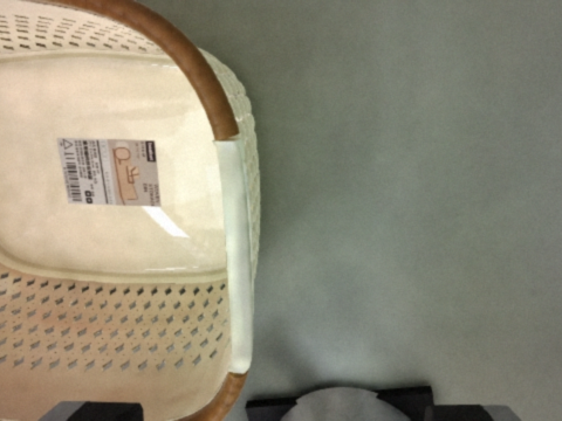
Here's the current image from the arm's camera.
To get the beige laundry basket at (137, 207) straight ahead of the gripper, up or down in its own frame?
up

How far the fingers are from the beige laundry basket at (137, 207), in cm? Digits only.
28.9

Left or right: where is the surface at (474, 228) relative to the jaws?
right

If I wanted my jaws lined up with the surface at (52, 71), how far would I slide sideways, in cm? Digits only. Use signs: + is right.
-18.6

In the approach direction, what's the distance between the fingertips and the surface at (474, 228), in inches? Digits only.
9.7

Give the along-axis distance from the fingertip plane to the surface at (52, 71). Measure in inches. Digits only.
9.2

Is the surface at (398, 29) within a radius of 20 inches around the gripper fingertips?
yes

